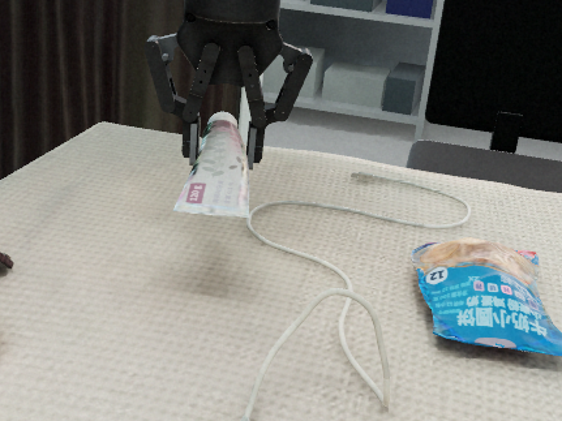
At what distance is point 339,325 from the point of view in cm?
64.7

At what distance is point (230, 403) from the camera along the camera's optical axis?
548 millimetres

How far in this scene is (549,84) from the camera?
1.980m

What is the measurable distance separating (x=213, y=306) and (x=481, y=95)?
150.3 cm

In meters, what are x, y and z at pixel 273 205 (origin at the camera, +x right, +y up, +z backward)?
(-0.008, 0.005, -0.868)

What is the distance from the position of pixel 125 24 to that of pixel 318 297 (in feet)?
3.008

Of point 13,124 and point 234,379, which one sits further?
point 13,124

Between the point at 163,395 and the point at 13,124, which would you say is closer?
the point at 163,395

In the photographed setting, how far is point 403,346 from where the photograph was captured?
0.638 m

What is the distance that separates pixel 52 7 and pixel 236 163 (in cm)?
71.5

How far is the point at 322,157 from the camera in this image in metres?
1.037

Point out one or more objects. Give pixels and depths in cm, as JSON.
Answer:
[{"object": "blue snack bag", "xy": [451, 280], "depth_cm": 68.1}, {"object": "white toothpaste tube", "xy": [209, 183], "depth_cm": 63.4}, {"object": "white cable", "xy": [374, 318], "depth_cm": 51.8}]

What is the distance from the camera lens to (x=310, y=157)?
1.032 m

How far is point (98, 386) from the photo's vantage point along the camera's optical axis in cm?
55.1

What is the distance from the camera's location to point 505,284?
0.671 meters

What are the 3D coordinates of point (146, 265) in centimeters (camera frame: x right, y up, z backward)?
(-11.5, -4.7, -71.9)

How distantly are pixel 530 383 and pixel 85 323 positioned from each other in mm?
326
